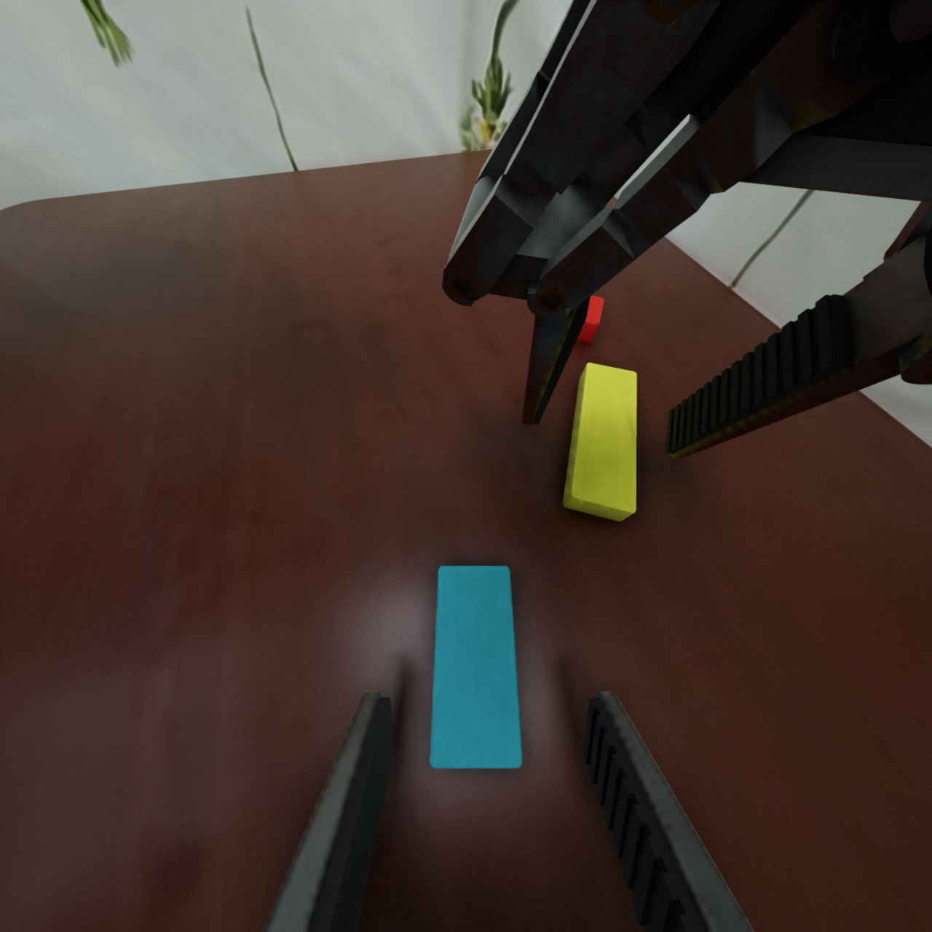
will need to grip the turquoise block @ <471, 735>, how wide is it
~2.8 cm
What depth does the camera see the turquoise block @ <471, 735> at?
~9.1 cm
